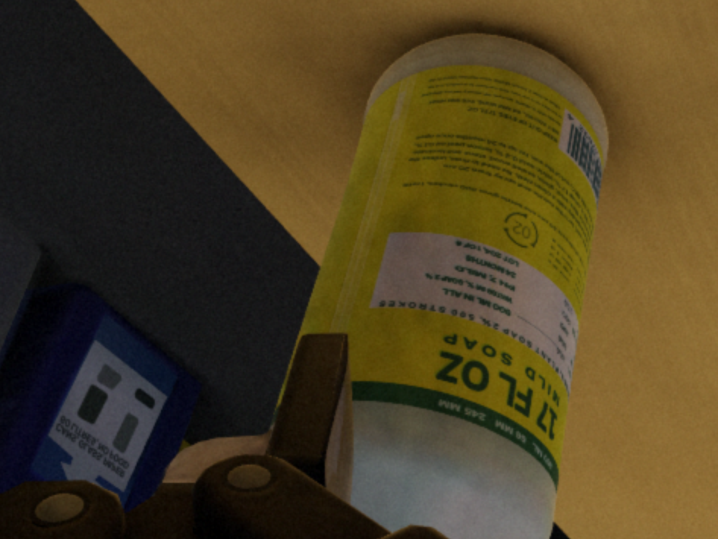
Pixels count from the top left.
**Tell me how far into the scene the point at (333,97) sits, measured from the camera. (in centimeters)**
about 32 cm

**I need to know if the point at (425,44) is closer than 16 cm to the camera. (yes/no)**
no

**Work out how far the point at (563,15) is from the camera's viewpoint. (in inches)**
about 11 in

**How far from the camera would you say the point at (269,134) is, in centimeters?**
about 34 cm

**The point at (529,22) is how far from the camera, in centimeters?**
about 28 cm

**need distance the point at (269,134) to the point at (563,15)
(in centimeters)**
about 11 cm

